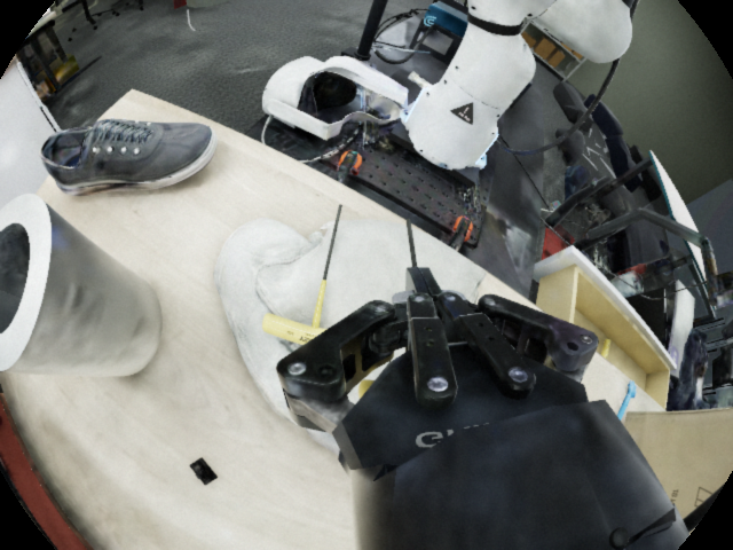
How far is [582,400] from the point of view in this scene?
0.066 metres

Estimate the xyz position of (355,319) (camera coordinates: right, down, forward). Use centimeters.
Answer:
(-0.4, 1.8, 11.4)

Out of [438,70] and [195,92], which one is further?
[195,92]

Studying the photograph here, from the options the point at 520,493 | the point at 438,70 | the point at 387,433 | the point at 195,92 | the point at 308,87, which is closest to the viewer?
the point at 520,493

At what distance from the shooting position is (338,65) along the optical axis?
0.357 metres

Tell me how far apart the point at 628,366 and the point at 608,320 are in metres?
0.270

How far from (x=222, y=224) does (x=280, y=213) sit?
60mm

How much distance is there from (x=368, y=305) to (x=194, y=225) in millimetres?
223

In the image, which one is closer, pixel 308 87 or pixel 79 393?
pixel 79 393

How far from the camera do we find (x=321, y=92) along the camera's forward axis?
0.449m

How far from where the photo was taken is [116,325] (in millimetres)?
137

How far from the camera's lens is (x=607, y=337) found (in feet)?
1.933

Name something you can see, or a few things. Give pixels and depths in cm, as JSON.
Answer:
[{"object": "small black clip", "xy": [205, 472], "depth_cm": 17.8}, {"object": "headset", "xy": [309, 80], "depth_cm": 39.7}, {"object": "small hex key", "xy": [294, 328], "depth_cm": 20.2}, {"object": "grey shoe", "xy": [159, 165], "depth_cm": 21.9}]

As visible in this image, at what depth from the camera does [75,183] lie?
0.624 ft

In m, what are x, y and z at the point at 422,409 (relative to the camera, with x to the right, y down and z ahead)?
(0.015, 0.038, 0.073)

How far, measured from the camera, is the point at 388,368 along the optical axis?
9.4 centimetres

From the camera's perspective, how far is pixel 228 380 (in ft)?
0.714

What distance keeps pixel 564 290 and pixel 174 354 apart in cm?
62.9
